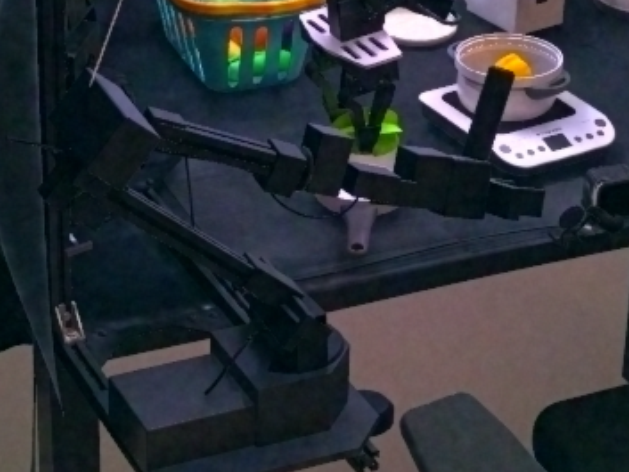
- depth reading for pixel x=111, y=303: 2.25 m
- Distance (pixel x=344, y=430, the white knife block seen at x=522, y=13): 0.90 m
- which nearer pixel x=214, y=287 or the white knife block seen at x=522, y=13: pixel x=214, y=287
